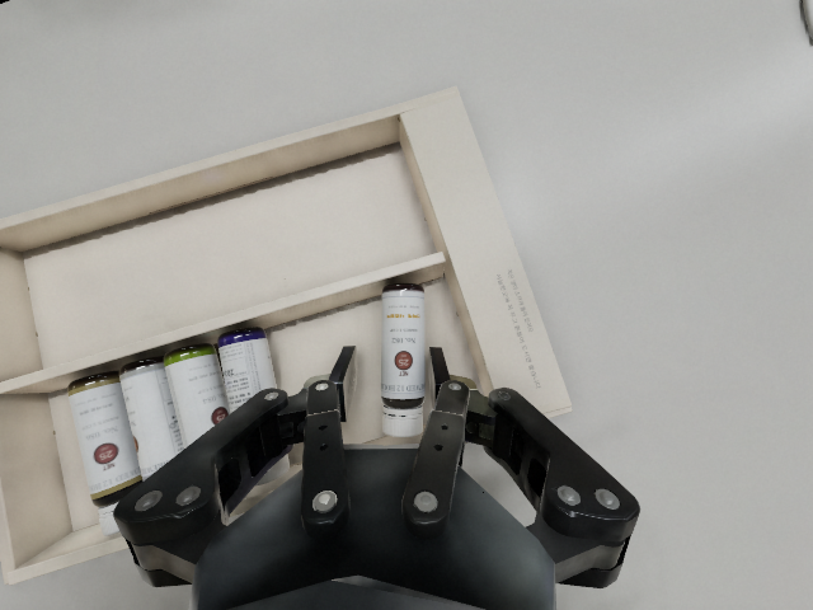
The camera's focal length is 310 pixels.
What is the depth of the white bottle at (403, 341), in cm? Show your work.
True size ≈ 6.3 cm
Edges: (403, 283), (403, 408)
Size in the image = 408 − 283 = 125 px
Distance = focal length × true size ÷ size in the image = 310 × 6.3 ÷ 125 = 15.6 cm
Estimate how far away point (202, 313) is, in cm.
18.6
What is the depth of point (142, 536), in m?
0.078
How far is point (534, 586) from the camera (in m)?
0.066
